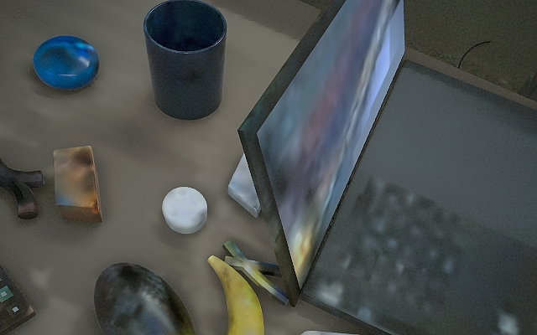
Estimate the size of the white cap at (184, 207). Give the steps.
Real size ≈ 4.6 cm
Edges: (184, 186), (184, 233)
Size in pixels = 233 − 186 = 47 px
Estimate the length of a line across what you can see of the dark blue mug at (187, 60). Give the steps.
Real size ≈ 7.7 cm
Edges: (148, 60), (224, 60)
Size in pixels = 224 − 148 = 76 px
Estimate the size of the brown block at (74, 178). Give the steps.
Real size ≈ 7.2 cm
Edges: (71, 148), (79, 221)
Size in pixels = √((79 − 71)² + (221 − 148)²) = 73 px
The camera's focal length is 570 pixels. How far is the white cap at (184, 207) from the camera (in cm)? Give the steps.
Depth = focal length × real size / size in pixels = 570 × 4.6 / 47 = 55.8 cm
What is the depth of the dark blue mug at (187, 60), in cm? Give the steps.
Depth = focal length × real size / size in pixels = 570 × 7.7 / 76 = 57.8 cm
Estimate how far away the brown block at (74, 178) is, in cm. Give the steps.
Depth = focal length × real size / size in pixels = 570 × 7.2 / 73 = 56.2 cm
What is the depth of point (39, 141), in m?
0.599
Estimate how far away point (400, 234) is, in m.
0.559
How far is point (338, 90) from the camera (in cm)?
49.7
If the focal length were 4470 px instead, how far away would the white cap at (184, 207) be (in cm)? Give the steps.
Depth = focal length × real size / size in pixels = 4470 × 4.6 / 47 = 437.5 cm
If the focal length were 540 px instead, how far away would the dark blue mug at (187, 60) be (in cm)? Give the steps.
Depth = focal length × real size / size in pixels = 540 × 7.7 / 76 = 54.7 cm
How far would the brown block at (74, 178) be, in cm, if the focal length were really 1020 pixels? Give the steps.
Depth = focal length × real size / size in pixels = 1020 × 7.2 / 73 = 100.6 cm
